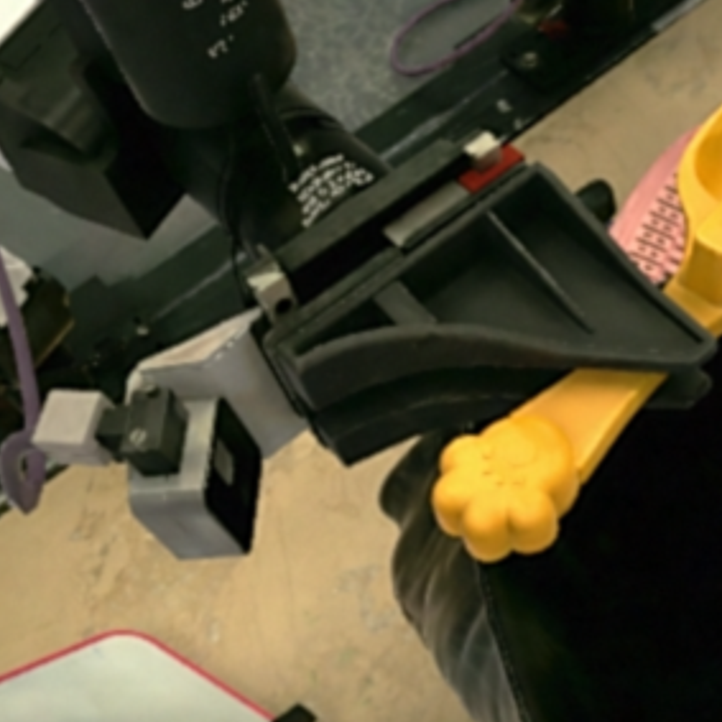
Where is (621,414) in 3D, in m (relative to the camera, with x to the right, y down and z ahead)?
(0.076, 0.016, 0.285)

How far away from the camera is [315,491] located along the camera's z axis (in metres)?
0.775

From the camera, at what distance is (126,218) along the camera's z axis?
400 mm

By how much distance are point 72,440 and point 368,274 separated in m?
0.098

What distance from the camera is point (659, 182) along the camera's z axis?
74.8 centimetres

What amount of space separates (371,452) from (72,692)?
0.387m

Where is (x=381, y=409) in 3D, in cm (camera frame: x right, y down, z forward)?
(0.7, 1.6, 32.1)

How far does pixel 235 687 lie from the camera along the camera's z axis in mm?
695

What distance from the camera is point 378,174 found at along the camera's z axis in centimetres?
33.6

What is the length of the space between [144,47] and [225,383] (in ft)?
0.333

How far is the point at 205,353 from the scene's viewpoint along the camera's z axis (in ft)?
1.020

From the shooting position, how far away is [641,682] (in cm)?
60.9

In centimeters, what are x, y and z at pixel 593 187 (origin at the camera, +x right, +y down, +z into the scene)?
(18.6, -13.5, 80.7)

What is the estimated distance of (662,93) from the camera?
0.937m

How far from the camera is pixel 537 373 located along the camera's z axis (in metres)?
0.311
